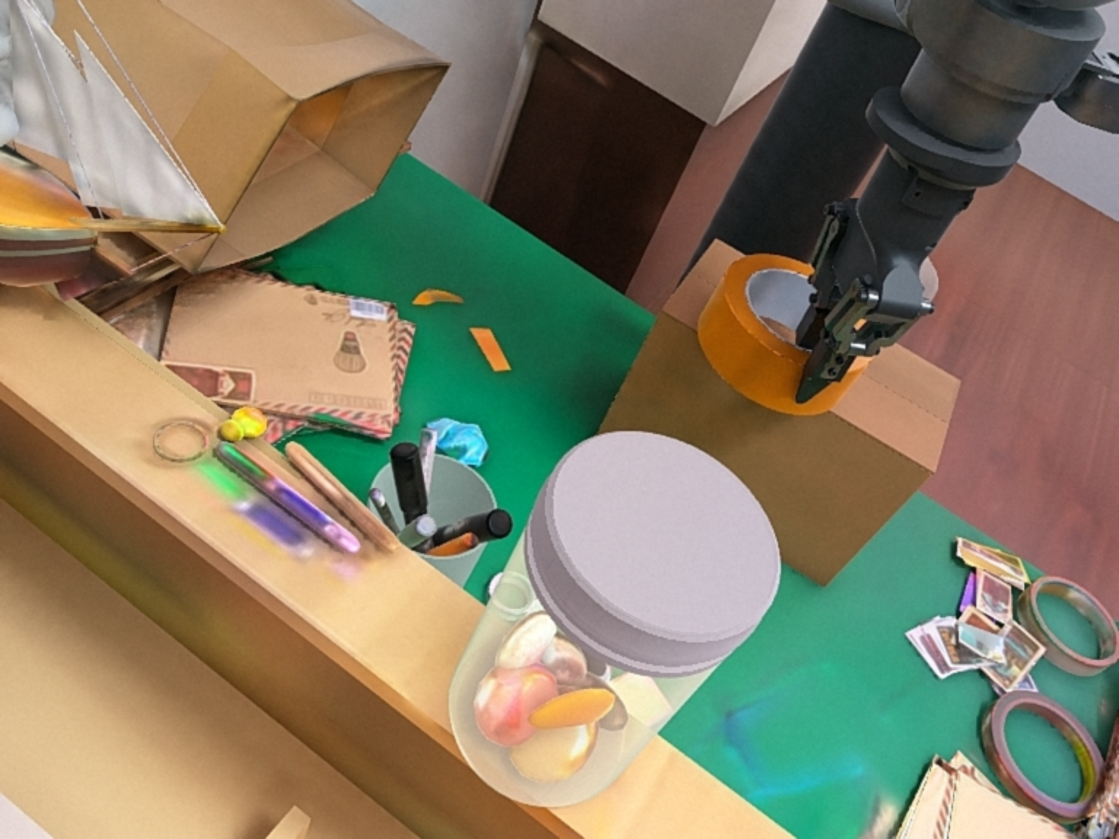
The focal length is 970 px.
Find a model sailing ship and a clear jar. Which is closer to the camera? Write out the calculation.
Model sailing ship: at (155, 188), depth ~ 39.7 cm
Clear jar: at (519, 731), depth ~ 36.0 cm
Depths: 36.0 < 39.7
Closer to the camera: clear jar
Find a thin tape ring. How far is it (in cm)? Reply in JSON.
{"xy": [1102, 615], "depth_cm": 84.2}
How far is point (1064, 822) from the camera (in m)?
0.70
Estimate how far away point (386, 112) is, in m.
0.79
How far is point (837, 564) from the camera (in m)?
0.76
